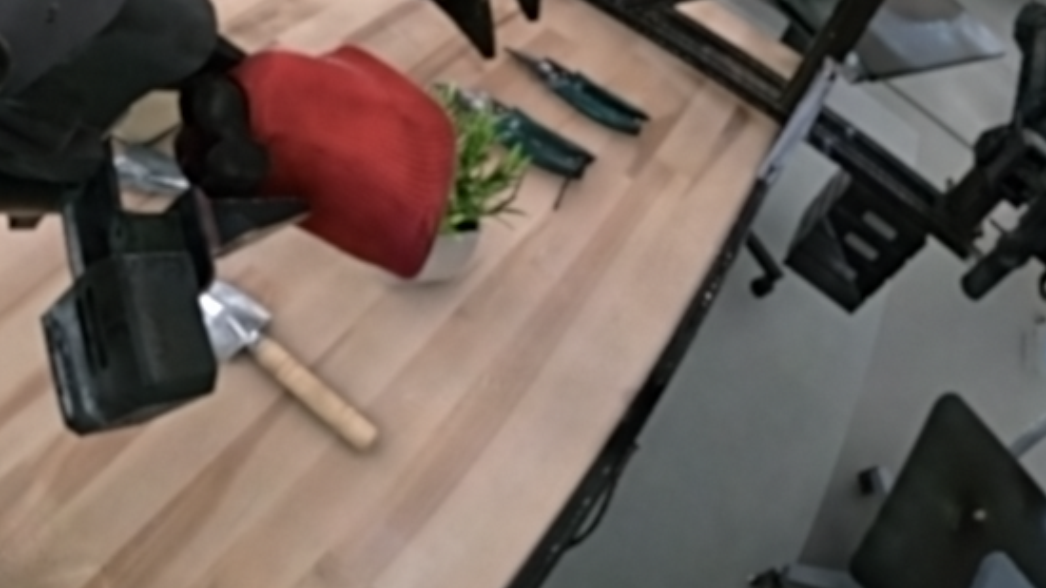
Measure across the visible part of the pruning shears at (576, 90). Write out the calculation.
Real size ≈ 16.0 cm
Edges: (506, 47), (642, 131)
Size in the image = √((642 - 506)² + (131 - 47)²) = 160 px
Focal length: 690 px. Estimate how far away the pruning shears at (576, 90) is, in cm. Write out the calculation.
Depth = focal length · real size / size in the image = 690 · 16.0 / 160 = 69.0 cm
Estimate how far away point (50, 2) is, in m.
0.131
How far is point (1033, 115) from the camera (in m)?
0.526
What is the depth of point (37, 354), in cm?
40.4
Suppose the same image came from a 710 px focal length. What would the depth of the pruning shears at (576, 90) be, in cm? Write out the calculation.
Depth = focal length · real size / size in the image = 710 · 16.0 / 160 = 71.0 cm
